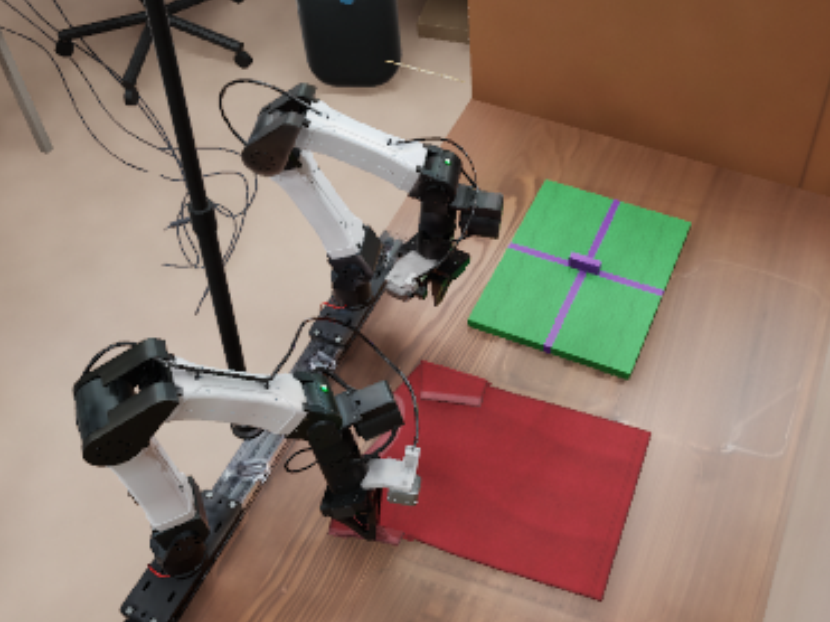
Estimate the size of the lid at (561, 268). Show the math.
Actual size ≈ 29.2 cm
Edges: (505, 249), (660, 301)
Apparent size = √((660 - 505)² + (301 - 249)²) = 163 px
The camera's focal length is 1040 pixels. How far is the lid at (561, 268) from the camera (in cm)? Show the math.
Distance = focal length × actual size / apparent size = 1040 × 29.2 / 163 = 186.3 cm
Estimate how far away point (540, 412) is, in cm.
165.6
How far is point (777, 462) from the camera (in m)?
1.615
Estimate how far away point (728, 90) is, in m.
1.914
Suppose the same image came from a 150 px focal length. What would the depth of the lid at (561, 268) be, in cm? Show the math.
Distance = focal length × actual size / apparent size = 150 × 29.2 / 163 = 26.9 cm
